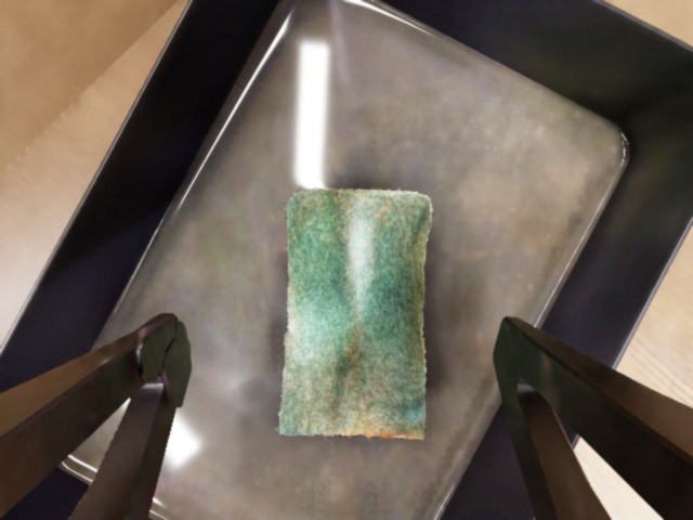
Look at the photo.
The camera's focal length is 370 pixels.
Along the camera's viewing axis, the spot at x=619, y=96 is 14.9 cm out.
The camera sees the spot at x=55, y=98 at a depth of 16.2 cm.
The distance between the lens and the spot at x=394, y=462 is 16.2 cm.
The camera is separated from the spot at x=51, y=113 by 16.6 cm.
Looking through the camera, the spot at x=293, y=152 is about 16.4 cm away.
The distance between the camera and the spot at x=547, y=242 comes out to 16.2 cm.
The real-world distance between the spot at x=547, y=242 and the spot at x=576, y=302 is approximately 2.9 cm.
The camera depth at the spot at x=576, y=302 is 14.9 cm.
